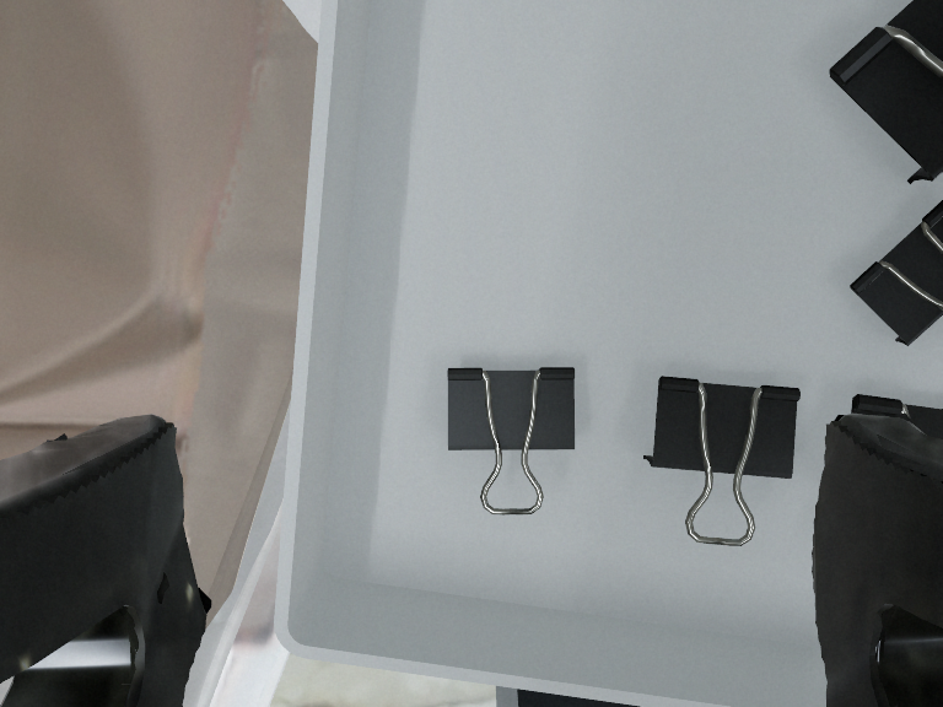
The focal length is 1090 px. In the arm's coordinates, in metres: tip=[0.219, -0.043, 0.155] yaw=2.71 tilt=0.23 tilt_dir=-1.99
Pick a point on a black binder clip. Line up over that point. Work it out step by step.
Black binder clip: at (544, 410)
Where the gripper would land: (486, 293)
Offset right in the picture ~ 0.008 m
Offset up in the picture ~ -0.017 m
Picture right, in the arm's axes = (cos(yaw), sin(yaw)) = (cos(2.71), sin(2.71)) = (-0.908, 0.418)
Picture up, in the arm's axes = (-sin(yaw), cos(yaw)) = (-0.418, -0.908)
Move = offset right * picture right + offset up * picture up = 0.008 * (-0.908, 0.418) + (-0.017) * (-0.418, -0.908) = (0.000, 0.019) m
Target = tip + move = (0.219, -0.043) + (0.000, 0.019) = (0.219, -0.024) m
Length of the move = sqrt(0.000**2 + 0.019**2) = 0.019 m
Lined up already (within 0.02 m)? 0.019 < 0.02, so yes
